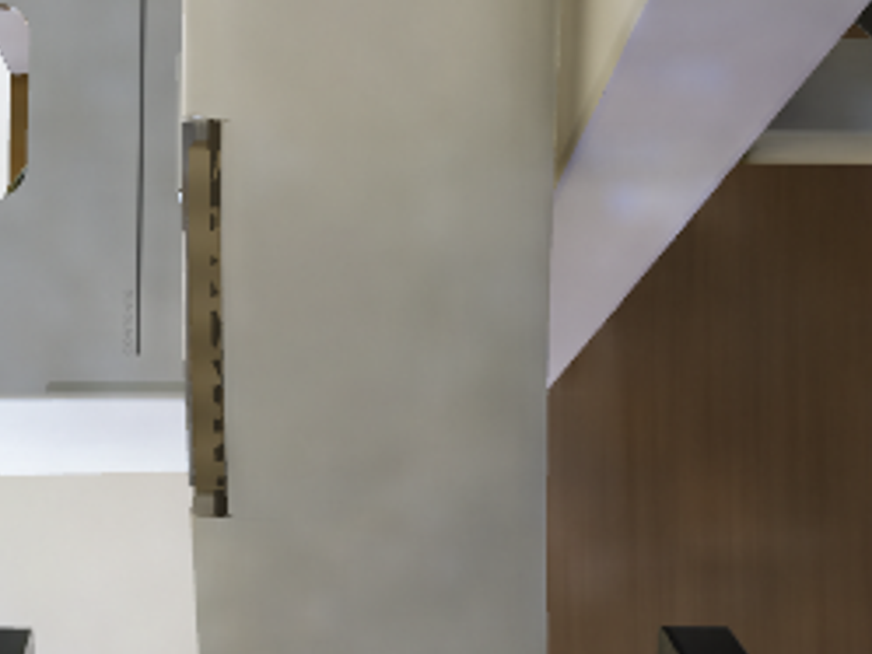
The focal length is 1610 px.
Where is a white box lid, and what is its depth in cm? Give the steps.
Location: (432, 463)
Edges: (182, 347), (549, 347)
Apparent size = 549 - 182 = 367 px
Actual size: about 4.0 cm
Distance = focal length * actual size / apparent size = 1610 * 4.0 / 367 = 17.5 cm
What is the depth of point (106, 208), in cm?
82.6
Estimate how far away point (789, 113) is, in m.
1.19
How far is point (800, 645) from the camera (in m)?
1.35
